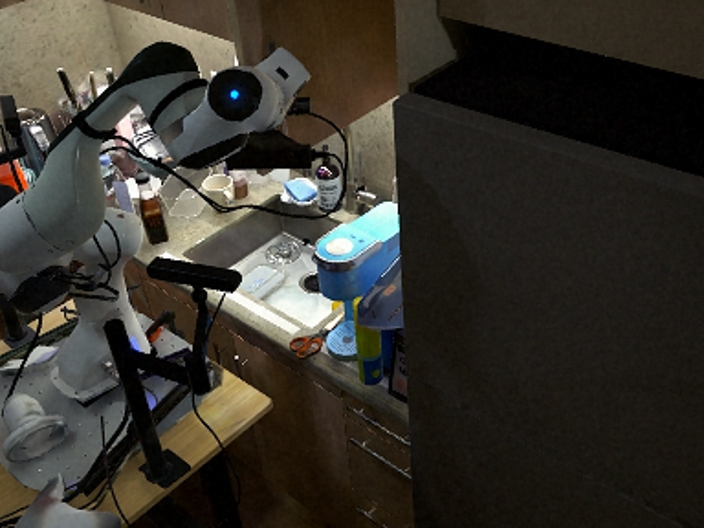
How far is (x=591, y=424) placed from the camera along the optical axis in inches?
44.70

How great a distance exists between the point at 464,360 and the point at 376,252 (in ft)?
1.772

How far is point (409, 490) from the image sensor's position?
1952mm

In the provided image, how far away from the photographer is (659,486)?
110.7 cm

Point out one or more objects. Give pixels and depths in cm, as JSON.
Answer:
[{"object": "white flanged cylinder", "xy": [32, 431], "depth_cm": 158.5}]

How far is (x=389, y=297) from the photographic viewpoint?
1591 millimetres

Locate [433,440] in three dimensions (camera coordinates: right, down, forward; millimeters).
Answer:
(150, 326, 1442)

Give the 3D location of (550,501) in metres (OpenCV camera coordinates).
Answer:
(0.331, 0.395, 1.296)

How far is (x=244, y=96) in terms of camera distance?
1.033 m

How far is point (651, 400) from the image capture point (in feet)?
3.389

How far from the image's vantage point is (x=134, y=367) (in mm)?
1363

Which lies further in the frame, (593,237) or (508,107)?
(508,107)

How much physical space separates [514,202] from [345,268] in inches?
28.52

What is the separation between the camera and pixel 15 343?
191.9cm

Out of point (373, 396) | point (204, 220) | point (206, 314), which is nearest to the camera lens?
point (206, 314)

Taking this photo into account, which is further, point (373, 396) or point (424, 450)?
point (373, 396)

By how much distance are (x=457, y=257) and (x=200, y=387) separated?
1.663ft

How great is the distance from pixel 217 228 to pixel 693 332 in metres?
1.660
